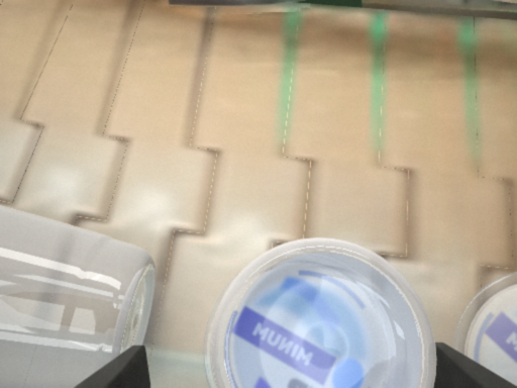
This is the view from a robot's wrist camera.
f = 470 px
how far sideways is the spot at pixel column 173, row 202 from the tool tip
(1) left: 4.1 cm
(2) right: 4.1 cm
(1) left: 4.1 cm
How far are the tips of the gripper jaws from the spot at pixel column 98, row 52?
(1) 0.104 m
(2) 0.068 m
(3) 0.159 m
(3) 0.159 m
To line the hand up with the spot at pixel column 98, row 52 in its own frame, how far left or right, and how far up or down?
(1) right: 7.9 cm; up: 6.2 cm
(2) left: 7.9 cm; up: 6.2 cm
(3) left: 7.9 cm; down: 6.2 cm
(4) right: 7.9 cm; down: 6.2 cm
(2) left: 7.9 cm; up: 6.2 cm
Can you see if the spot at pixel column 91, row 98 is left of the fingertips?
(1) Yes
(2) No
(1) Yes
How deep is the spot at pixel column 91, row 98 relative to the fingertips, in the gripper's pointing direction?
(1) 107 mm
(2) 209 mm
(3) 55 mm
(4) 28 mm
(1) 107 mm
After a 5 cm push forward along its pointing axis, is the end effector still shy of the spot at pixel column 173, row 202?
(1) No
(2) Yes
(2) Yes
